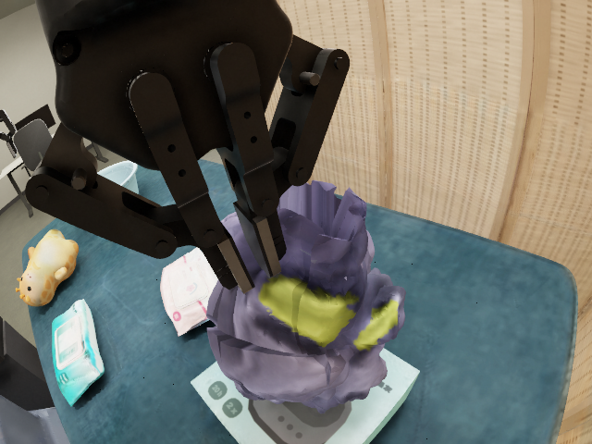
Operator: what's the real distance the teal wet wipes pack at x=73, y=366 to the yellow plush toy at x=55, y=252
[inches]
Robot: 12.6 inches
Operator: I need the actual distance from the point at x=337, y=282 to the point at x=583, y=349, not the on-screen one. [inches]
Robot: 41.8 inches
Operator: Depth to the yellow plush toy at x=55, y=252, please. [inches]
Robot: 20.5 inches
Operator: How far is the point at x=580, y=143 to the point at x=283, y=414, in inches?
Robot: 33.2 inches
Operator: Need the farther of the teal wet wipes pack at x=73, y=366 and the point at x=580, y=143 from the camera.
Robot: The point at x=580, y=143
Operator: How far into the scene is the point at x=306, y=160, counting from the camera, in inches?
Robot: 4.7 inches
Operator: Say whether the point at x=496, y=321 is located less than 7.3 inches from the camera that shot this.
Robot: No
